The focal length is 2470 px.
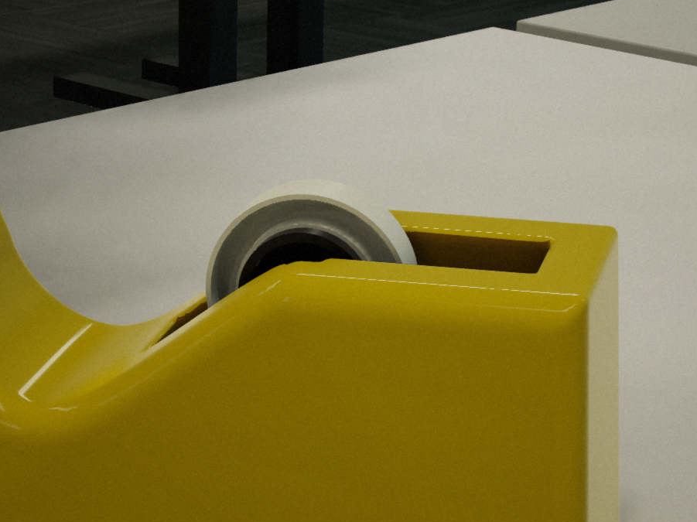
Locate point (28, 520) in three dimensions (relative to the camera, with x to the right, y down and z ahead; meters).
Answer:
(-0.060, 0.048, 0.461)

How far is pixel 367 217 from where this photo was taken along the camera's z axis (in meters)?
0.46

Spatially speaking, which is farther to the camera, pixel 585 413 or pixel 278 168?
pixel 278 168

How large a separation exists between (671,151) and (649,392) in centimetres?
23.5

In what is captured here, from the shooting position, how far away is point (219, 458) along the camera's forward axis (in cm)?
44.9

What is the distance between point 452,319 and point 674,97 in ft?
1.52

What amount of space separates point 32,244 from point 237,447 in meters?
0.25

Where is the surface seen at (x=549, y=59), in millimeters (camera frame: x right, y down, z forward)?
(76, -77, 937)

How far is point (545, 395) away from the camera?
1.421 ft

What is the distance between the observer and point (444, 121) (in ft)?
2.74

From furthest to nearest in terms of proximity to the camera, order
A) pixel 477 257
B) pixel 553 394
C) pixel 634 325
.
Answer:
pixel 634 325
pixel 477 257
pixel 553 394

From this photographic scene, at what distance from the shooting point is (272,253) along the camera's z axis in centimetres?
46.2

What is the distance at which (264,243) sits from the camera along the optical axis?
0.46 meters

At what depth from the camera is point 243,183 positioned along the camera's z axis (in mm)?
754

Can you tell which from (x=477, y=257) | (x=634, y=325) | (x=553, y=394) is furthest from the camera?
(x=634, y=325)

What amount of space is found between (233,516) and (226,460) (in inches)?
0.43

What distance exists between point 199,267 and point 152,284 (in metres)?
0.02

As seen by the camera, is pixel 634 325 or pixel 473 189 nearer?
pixel 634 325

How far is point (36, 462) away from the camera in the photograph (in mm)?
458

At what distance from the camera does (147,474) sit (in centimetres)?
45.3

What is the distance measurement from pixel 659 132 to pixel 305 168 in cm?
13.1

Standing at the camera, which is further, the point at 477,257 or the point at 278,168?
the point at 278,168

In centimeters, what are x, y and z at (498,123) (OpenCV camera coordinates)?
(5.1, -4.7, 83.6)
